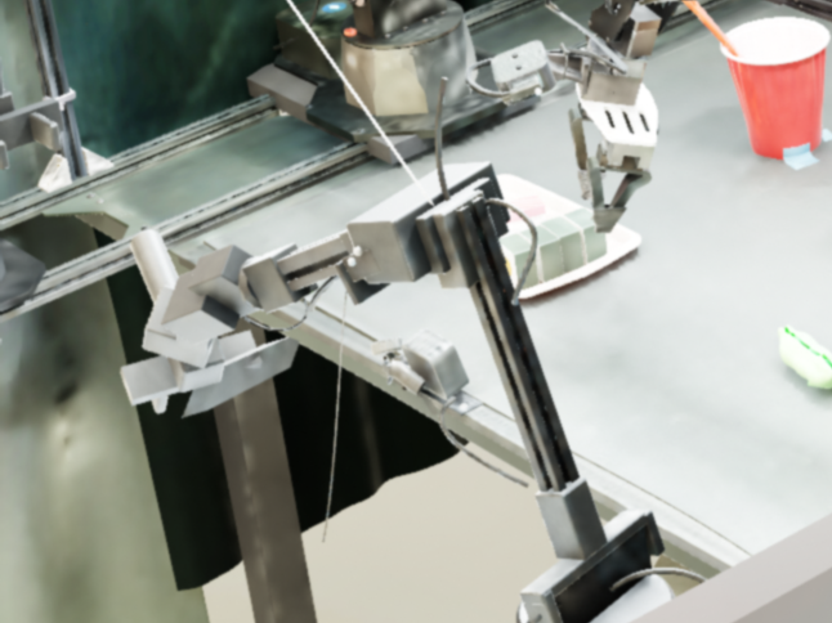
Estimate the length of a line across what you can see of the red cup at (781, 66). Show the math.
Actual span ≈ 12.9 cm
Edge pixels: (768, 18), (803, 145)
Span in the image = √((803 - 768)² + (145 - 18)²) = 132 px
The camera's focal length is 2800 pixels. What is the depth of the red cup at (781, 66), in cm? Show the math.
Depth = focal length · actual span / span in the image = 2800 · 12.9 / 132 = 273.6 cm
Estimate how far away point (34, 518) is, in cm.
281.0
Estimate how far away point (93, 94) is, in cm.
273.7
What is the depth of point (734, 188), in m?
2.608
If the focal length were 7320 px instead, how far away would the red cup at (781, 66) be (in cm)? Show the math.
Depth = focal length · actual span / span in the image = 7320 · 12.9 / 132 = 715.4 cm
